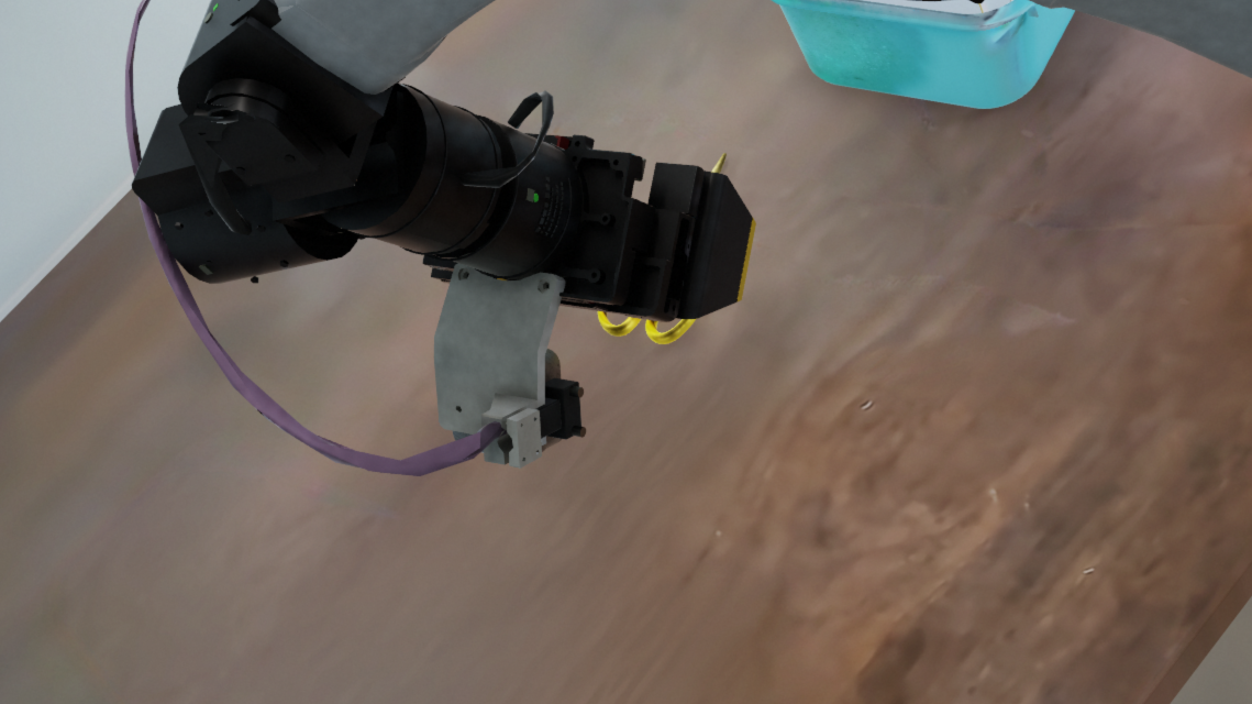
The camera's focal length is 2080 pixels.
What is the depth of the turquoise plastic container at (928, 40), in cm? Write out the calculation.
True span ≈ 11.8 cm
Edges: (782, 11), (1046, 64)
Span in pixels = sqrt((1046 - 782)^2 + (64 - 11)^2) = 269 px
Distance from the camera = focal length * true span / span in pixels = 2080 * 11.8 / 269 = 91.2 cm
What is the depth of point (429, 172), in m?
0.742
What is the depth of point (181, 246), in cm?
80.2
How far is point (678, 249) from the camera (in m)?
0.826
